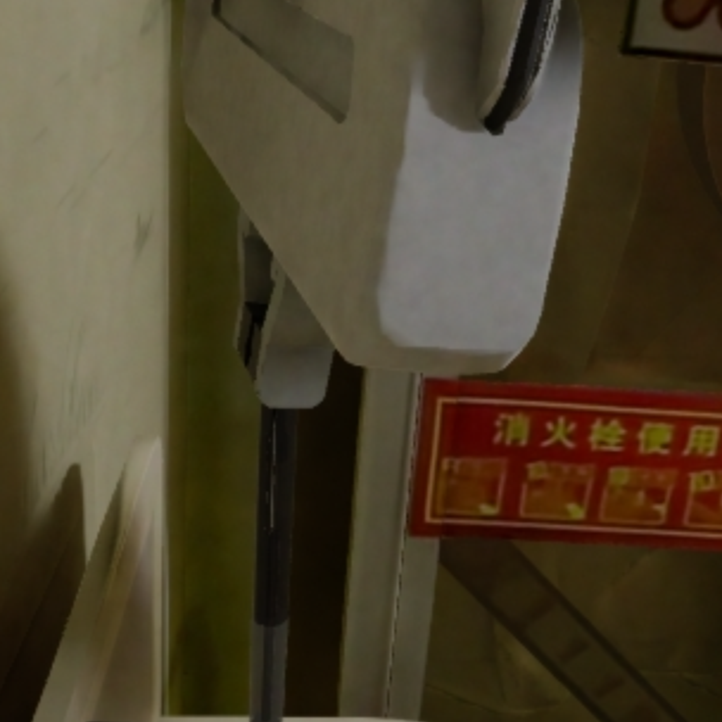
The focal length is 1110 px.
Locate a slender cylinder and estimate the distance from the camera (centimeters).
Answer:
(271, 535), 31.8 centimeters

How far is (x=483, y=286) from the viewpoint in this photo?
193mm

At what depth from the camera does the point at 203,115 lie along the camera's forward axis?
32.3 cm

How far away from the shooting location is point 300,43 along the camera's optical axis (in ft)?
0.795

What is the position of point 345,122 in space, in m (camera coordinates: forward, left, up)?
(0.203, 0.003, 0.044)

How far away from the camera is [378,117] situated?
0.186 meters

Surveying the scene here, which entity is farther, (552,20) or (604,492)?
(604,492)

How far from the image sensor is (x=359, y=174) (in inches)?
7.62

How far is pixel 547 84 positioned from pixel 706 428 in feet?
2.292

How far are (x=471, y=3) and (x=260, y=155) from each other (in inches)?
3.55

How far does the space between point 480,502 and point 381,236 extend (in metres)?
0.702

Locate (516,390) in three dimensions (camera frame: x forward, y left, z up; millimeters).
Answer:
(827, -116, -21)

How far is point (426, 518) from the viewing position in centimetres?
87.2

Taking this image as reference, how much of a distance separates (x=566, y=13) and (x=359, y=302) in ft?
0.202

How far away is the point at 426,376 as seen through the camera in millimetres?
818

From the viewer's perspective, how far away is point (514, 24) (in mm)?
171
